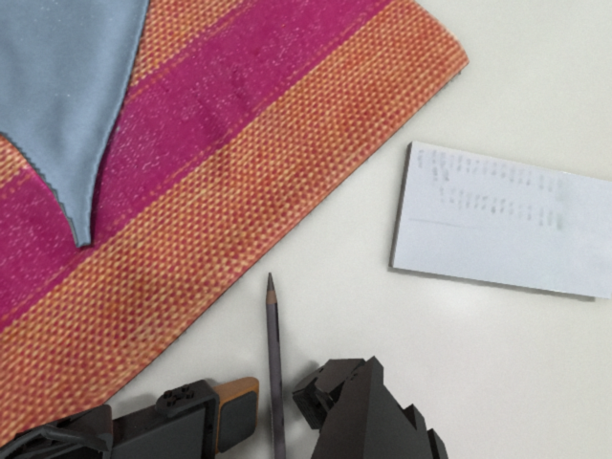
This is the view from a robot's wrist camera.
Q: Is it the surface at (285, 43) or the black pencil @ (273, 371) that's closer to the camera? Tell me briefly.
A: the black pencil @ (273, 371)
Q: the depth at the white notebook @ (448, 194)? Answer in a sentence.
A: Its depth is about 16.2 cm.
Q: What distance separates the surface at (352, 144) from the camera? Answer in a sentence.
A: Its depth is about 15.9 cm.
Q: Tell me the distance from the camera to the surface at (292, 102). Answer in a sentence.
A: The depth is 16.1 cm.
Q: How far is the surface at (23, 243) from me, looking through this camera? Tell me briefly.
A: Approximately 14.3 cm.
Q: In this picture, how far from the camera is the surface at (345, 352)? Tell me briefly.
A: Around 15.6 cm.
Q: What depth does the camera see the surface at (270, 218) at? Answer in a sentence.
A: Its depth is about 15.1 cm.
Q: From the camera, how far is the surface at (407, 305)? Answer in a sentence.
A: The surface at (407, 305) sits about 16.1 cm away.
